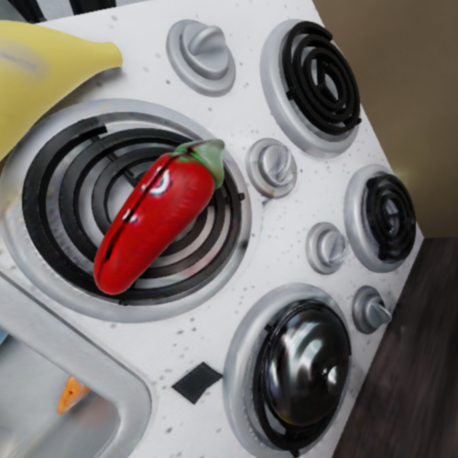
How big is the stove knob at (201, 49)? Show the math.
Actual size ≈ 3.6 cm
Opposite edges: (179, 45), (228, 55)
Size in the image = sqrt((228 - 179)^2 + (55 - 45)^2) = 50 px
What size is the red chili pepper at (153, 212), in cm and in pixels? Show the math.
Actual size ≈ 8.7 cm
Opposite edges: (93, 276), (222, 140)
Size in the image = sqrt((222 - 93)^2 + (276 - 140)^2) = 187 px
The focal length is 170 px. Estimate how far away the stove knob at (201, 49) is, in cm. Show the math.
Distance from the camera = focal length * actual size / size in the image = 170 * 3.6 / 50 = 12.2 cm
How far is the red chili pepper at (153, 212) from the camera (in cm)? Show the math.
Distance from the camera = focal length * actual size / size in the image = 170 * 8.7 / 187 = 7.9 cm
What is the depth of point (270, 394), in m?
0.117
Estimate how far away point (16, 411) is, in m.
0.128
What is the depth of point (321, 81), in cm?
17.7
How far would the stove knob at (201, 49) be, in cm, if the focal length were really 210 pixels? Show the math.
Distance from the camera = focal length * actual size / size in the image = 210 * 3.6 / 50 = 15.1 cm
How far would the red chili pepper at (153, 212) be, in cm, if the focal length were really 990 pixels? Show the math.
Distance from the camera = focal length * actual size / size in the image = 990 * 8.7 / 187 = 46.1 cm
